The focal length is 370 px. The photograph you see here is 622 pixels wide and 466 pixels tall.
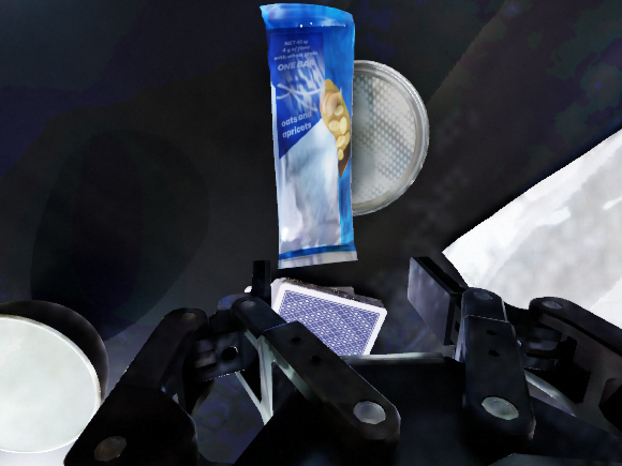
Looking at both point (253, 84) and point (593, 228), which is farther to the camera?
point (593, 228)

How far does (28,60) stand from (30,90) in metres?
0.019

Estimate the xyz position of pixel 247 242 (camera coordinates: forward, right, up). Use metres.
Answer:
(0.291, -0.051, -0.008)

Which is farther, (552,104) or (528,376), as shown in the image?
(552,104)

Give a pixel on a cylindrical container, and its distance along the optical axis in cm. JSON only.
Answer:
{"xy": [400, 188], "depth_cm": 23.1}

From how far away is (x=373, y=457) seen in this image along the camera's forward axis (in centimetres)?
7.0

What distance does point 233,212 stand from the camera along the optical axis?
28.3 cm

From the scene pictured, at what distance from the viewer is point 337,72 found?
0.194 m

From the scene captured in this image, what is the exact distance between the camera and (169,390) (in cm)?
8.7

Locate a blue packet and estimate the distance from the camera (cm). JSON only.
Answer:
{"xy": [316, 216], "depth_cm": 21.2}

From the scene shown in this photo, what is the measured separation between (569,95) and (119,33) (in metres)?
0.315

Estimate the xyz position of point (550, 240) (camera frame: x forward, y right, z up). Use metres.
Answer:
(0.310, 0.184, -0.006)

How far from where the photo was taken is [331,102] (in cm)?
19.5

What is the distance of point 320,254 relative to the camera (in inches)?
8.74

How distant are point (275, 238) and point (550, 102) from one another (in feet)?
0.729

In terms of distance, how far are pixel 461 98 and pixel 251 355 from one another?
243 mm

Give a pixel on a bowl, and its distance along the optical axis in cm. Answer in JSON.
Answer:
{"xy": [46, 376], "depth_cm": 28.8}

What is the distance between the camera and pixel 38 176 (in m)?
0.256

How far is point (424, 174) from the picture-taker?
29.2 centimetres

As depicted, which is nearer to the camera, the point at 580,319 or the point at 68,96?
the point at 580,319
